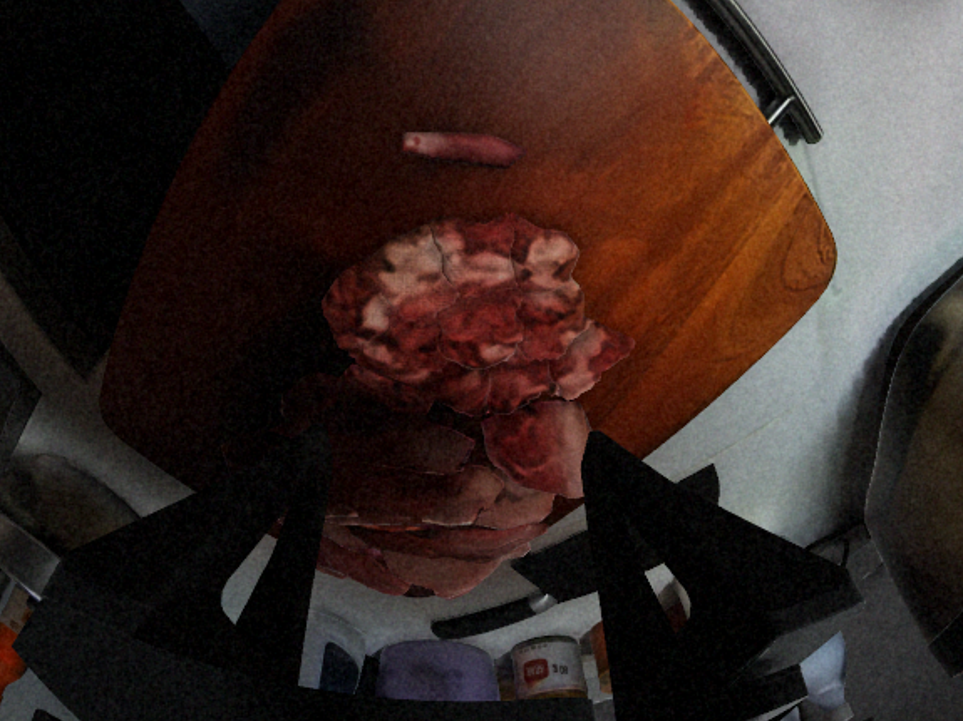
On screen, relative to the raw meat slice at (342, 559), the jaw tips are higher.
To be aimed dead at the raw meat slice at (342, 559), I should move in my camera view down.
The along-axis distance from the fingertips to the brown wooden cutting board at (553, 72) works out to 9.9 centimeters.
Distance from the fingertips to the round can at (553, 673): 43.7 centimeters.
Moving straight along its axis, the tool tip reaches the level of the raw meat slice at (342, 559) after 6.8 centimeters.
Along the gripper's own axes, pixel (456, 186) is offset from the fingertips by 0.1 centimeters to the left, 4.8 centimeters up and 9.9 centimeters forward.
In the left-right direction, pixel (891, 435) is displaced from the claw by 33.5 centimeters to the right.
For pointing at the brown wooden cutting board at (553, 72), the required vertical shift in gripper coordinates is up.
